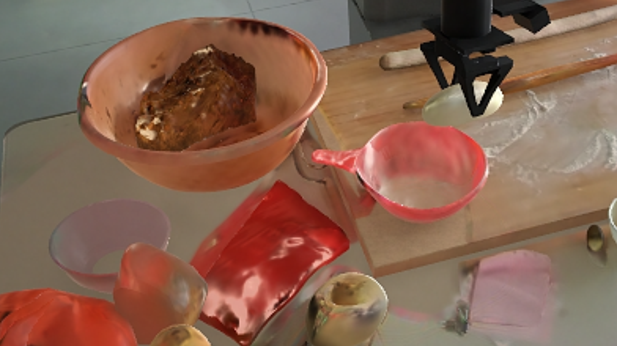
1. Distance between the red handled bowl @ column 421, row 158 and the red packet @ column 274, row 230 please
22.9cm
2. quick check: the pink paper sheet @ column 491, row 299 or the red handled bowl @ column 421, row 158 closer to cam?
the pink paper sheet
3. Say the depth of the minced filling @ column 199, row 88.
109.0cm
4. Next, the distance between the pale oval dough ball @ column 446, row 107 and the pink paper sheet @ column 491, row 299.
23.4cm
